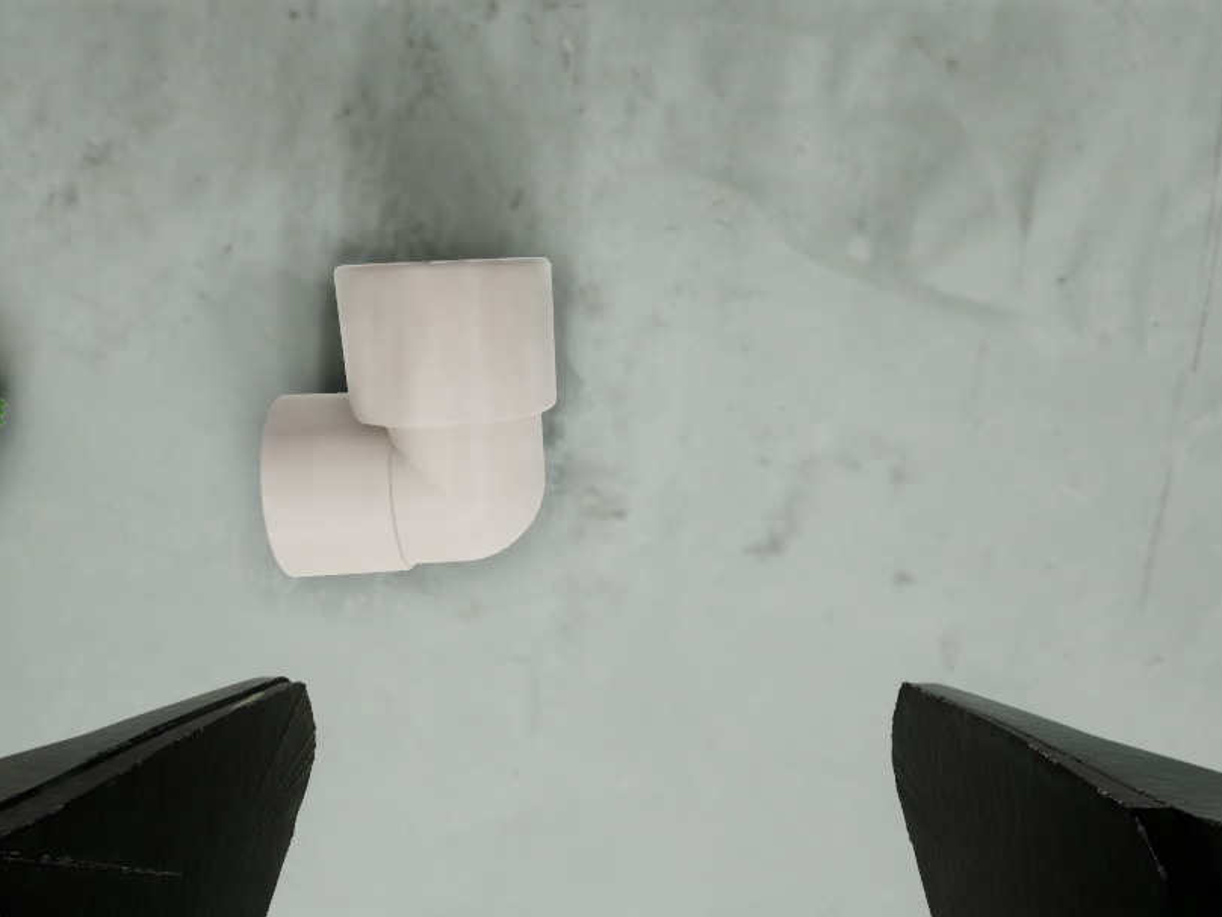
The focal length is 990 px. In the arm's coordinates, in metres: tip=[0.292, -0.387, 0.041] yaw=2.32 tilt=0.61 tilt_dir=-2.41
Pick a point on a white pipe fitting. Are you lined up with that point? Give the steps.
White pipe fitting: pixel (469, 377)
Going straight down, the gripper lands at: (604, 569)
Error right in the image ≈ -0.020 m
Error up in the image ≈ 0.037 m
Image right, in the arm's axes = (cos(yaw), sin(yaw)) = (cos(2.32), sin(2.32)) = (-0.681, 0.732)
Image up, in the arm's axes = (-sin(yaw), cos(yaw)) = (-0.732, -0.681)
Move = error right × image right + error up × image up = -0.020 × (-0.681, 0.732) + 0.037 × (-0.732, -0.681) = (-0.013, -0.040) m
New position = tip + move = (0.292, -0.387) + (-0.013, -0.040) = (0.279, -0.427) m
Distance to move = √((-0.013)² + (-0.040)²) = 0.042 m
Lined up (within 0.02 m)? 0.042 ≥ 0.02, so no
